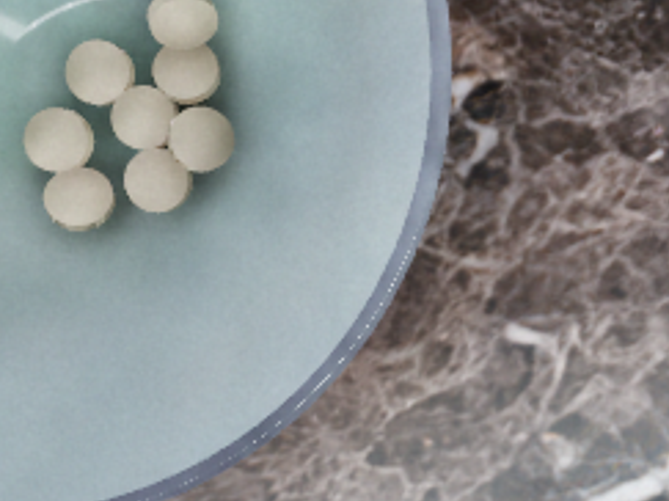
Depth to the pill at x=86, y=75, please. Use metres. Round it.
0.16 m
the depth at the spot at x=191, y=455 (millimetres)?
115 mm
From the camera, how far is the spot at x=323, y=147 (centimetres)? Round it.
14 cm
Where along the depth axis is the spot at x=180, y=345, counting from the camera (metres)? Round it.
0.14 m
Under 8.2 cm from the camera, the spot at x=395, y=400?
no
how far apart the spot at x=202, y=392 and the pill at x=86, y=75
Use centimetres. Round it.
7 cm
